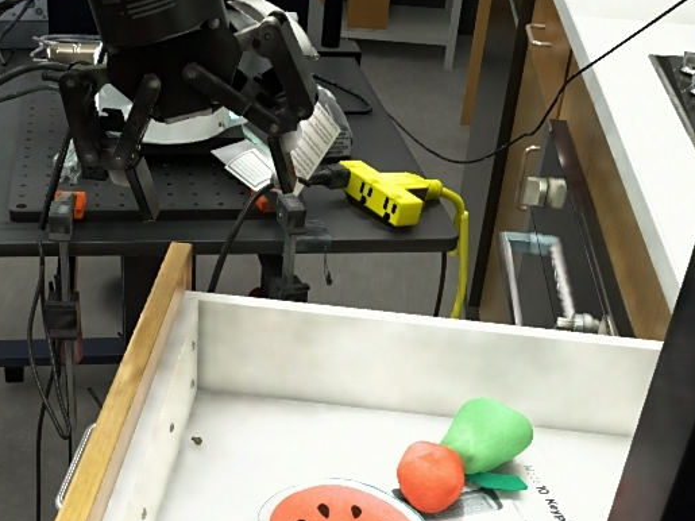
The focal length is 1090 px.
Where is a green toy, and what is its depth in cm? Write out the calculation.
Location: (494, 427)
Edges: (481, 485), (491, 398)
Size in pixels = sqrt((491 - 481)^2 + (485 - 398)^2) = 88 px
Real size: about 7.1 cm
Distance = focal length * real size / size in pixels = 1090 * 7.1 / 88 = 87.9 cm
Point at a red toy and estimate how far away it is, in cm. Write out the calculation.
Location: (443, 478)
Edges: (406, 450), (454, 499)
Size in pixels = sqrt((454 - 406)^2 + (499 - 450)^2) = 69 px
Real size: about 5.1 cm
Distance = focal length * real size / size in pixels = 1090 * 5.1 / 69 = 80.6 cm
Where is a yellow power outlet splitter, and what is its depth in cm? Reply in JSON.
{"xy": [374, 196], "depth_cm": 112.6}
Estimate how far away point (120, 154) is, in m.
0.67
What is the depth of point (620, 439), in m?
0.95
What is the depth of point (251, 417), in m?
0.95
